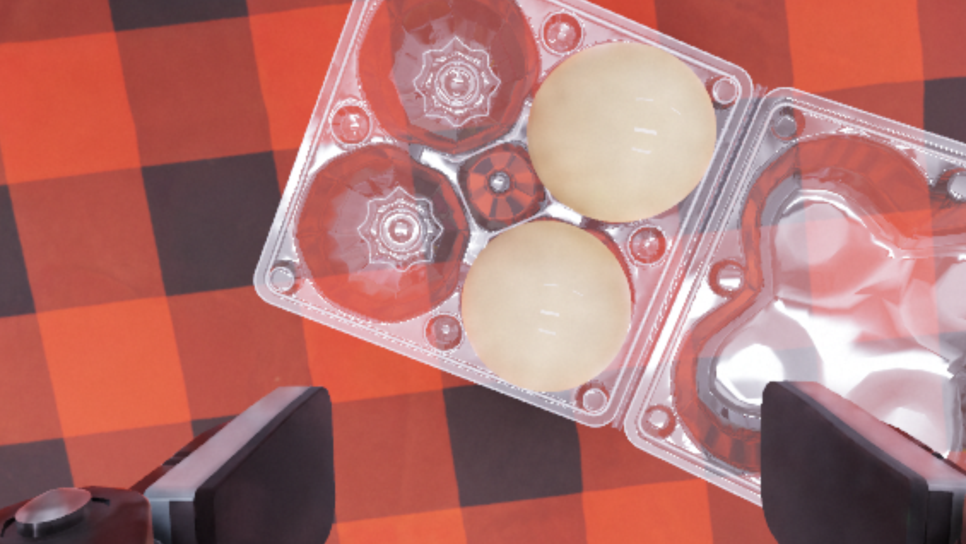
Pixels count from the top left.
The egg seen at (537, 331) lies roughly 4.6 centimeters from the fingertips.
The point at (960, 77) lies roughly 19.1 centimeters from the fingertips.
